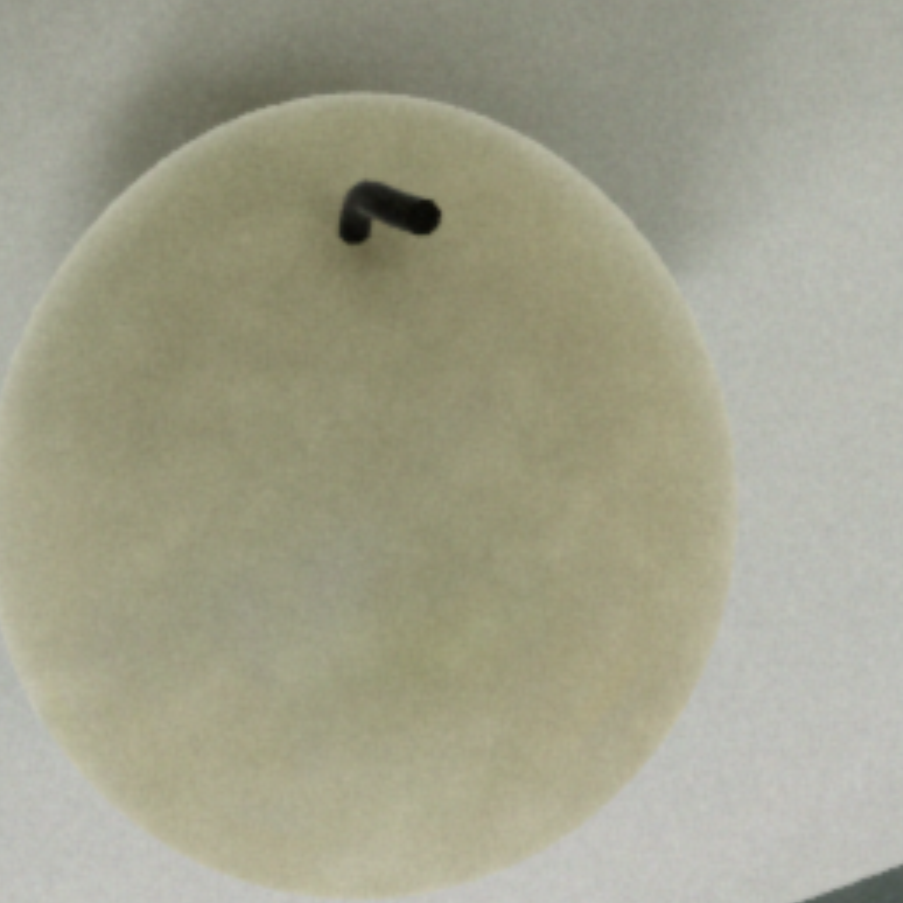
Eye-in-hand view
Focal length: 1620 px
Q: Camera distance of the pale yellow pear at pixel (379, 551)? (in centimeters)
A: 12 cm.
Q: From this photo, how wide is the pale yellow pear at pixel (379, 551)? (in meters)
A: 0.07 m.
